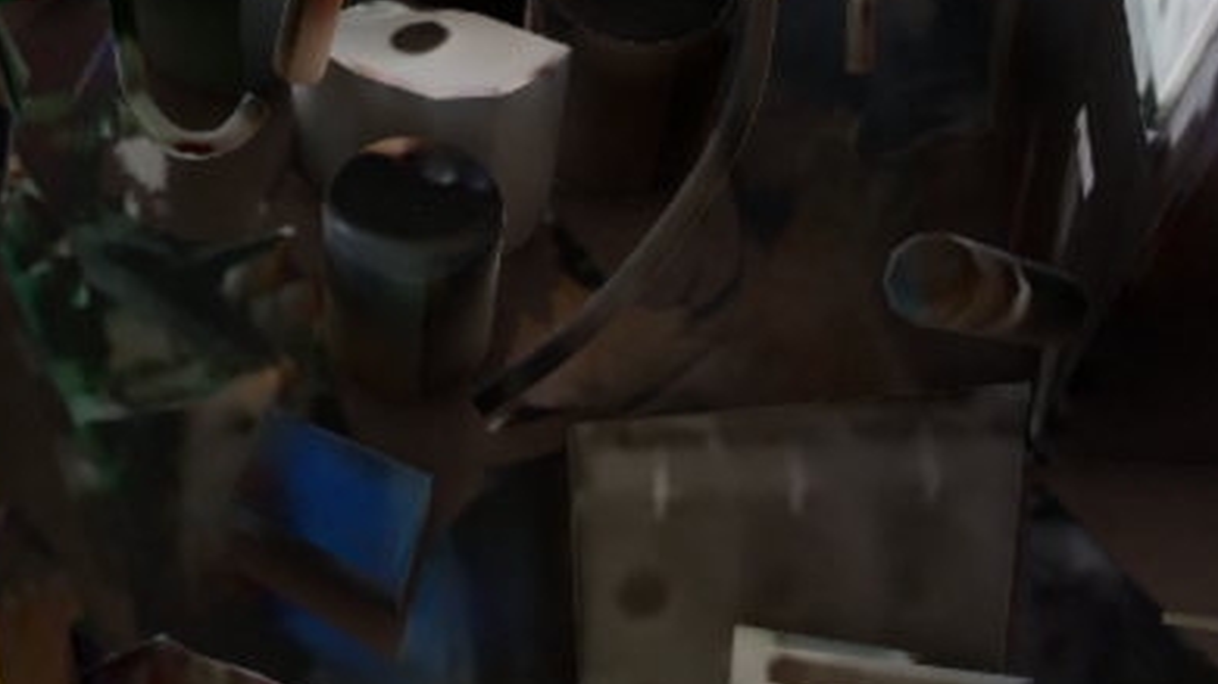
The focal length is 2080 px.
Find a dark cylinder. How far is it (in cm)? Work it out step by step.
Pixel: (382, 235)
Edge pixels: (415, 138), (415, 399)
Apparent size = 399 − 138 = 261 px
Actual size ≈ 7.7 cm
Distance from the camera = focal length × actual size / apparent size = 2080 × 7.7 / 261 = 61.4 cm
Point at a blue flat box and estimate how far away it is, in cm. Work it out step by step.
Pixel: (298, 507)
Edge pixels: (238, 471), (414, 547)
Apparent size = √((414 − 238)² + (547 − 471)²) = 192 px
Actual size ≈ 5.4 cm
Distance from the camera = focal length × actual size / apparent size = 2080 × 5.4 / 192 = 58.5 cm
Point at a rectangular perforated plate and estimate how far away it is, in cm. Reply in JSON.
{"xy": [766, 616], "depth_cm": 56.5}
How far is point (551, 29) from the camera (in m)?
0.601
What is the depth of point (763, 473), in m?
0.583
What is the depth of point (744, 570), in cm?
57.1
